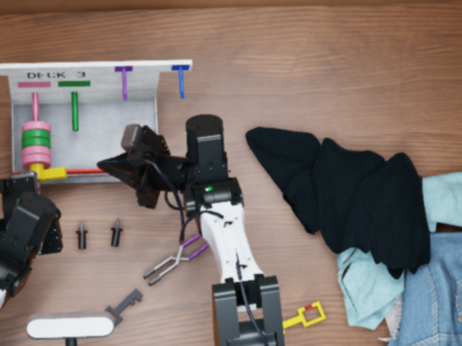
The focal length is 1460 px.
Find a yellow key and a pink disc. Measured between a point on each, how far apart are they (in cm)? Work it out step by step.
Yellow key: pixel (291, 321), depth ≈ 244.1 cm
Pink disc: pixel (36, 158), depth ≈ 232.9 cm
Gap in the image plane ≈ 49.3 cm
Depth gap = 244.1 − 232.9 = 11.2 cm
Total distance = √(gap in the image plane² + depth gap²) = √(49.3² + 11.2²) = 50.6 cm
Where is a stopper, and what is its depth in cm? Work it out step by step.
Location: (81, 243)
Opposite edges: (81, 220), (81, 249)
Size in the image = 249 − 220 = 29 px
Physical size ≈ 4.9 cm
Distance from the camera = focal length × physical size ÷ size in the image = 1460 × 4.9 ÷ 29 = 246.7 cm
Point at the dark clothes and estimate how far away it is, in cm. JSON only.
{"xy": [395, 223], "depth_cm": 243.1}
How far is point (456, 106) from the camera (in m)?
2.594
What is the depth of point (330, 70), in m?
2.591
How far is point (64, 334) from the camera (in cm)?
146.9
